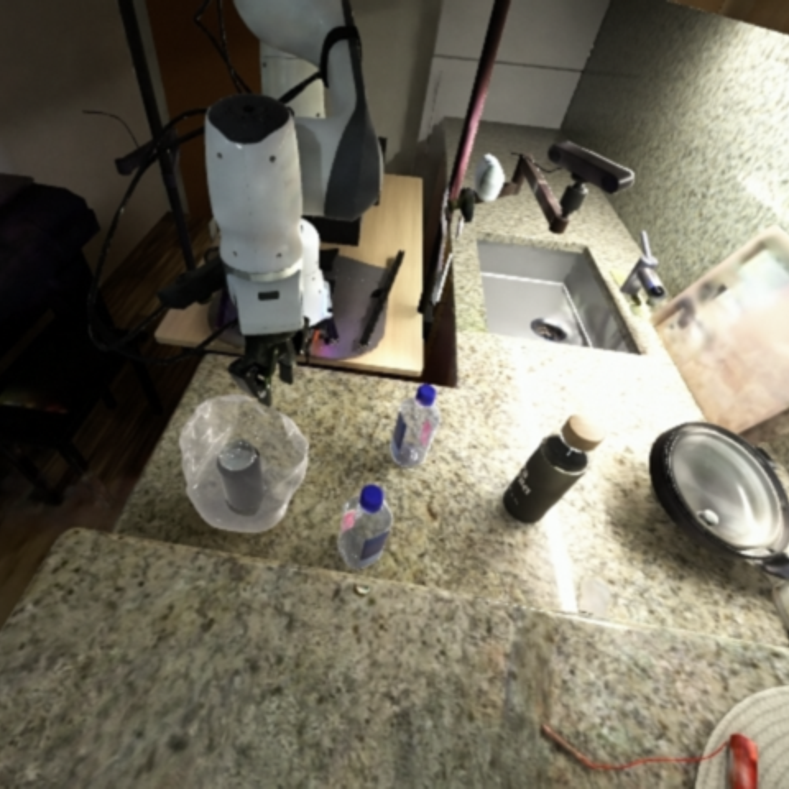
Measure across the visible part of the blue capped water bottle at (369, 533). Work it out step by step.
Physical span ≈ 6.6 cm
Opposite edges: (340, 526), (386, 538)
Span in the image = √((386 − 340)² + (538 − 526)²) = 48 px
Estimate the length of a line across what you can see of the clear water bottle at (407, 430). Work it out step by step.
Physical span ≈ 6.7 cm
Opposite edges: (394, 426), (432, 439)
Span in the image = √((432 − 394)² + (439 − 426)²) = 40 px
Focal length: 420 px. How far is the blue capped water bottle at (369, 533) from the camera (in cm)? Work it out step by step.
Distance = focal length × physical span ÷ span in the image = 420 × 6.6 ÷ 48 = 57.8 cm
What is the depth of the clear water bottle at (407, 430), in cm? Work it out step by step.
Distance = focal length × physical span ÷ span in the image = 420 × 6.7 ÷ 40 = 70.3 cm
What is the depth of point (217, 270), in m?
0.492
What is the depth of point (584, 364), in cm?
100.2
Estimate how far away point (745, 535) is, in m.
0.681
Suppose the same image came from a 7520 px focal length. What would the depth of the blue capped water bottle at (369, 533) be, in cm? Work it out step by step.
Distance = focal length × physical span ÷ span in the image = 7520 × 6.6 ÷ 48 = 1034.0 cm
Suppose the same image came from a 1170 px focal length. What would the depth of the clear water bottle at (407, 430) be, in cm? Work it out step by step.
Distance = focal length × physical span ÷ span in the image = 1170 × 6.7 ÷ 40 = 196.0 cm
